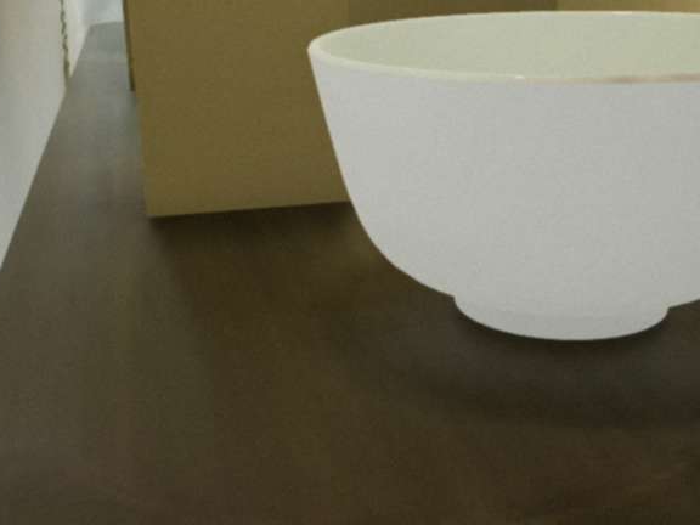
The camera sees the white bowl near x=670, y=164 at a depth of 18 centimeters.
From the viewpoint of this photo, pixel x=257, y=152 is 32 centimeters away.
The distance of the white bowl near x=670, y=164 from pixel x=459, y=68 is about 10 centimeters.
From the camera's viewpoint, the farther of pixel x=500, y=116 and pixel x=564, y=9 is pixel x=564, y=9.
